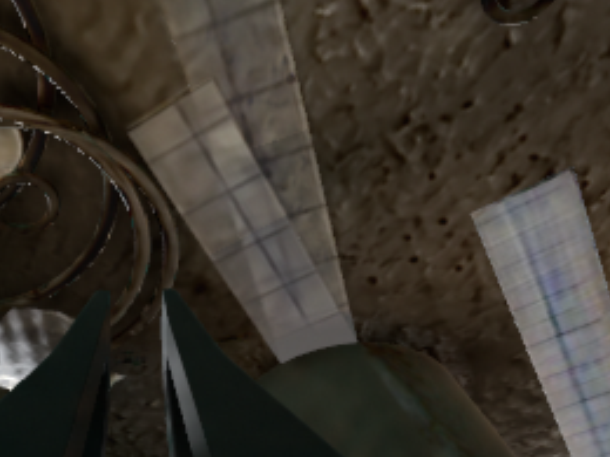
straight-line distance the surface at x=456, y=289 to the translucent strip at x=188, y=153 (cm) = 10.3
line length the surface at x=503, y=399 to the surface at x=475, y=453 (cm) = 7.0
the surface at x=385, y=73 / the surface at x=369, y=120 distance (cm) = 1.3
